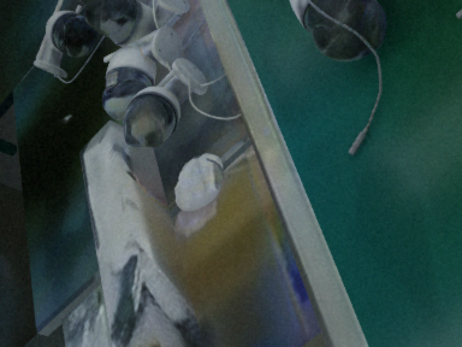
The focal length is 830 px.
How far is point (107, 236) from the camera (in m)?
1.270
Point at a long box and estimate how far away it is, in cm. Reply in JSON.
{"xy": [144, 282], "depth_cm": 116.6}
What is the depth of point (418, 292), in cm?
80.9
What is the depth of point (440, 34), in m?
0.900
